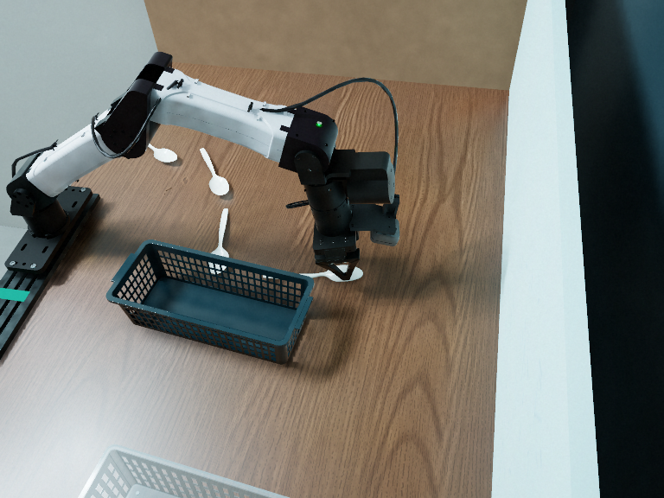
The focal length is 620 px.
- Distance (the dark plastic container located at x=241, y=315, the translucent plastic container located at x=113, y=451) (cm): 29.9
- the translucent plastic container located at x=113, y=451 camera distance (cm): 75.3
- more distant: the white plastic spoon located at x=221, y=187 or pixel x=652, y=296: white plastic spoon located at x=221, y=187
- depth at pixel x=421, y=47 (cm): 133.6
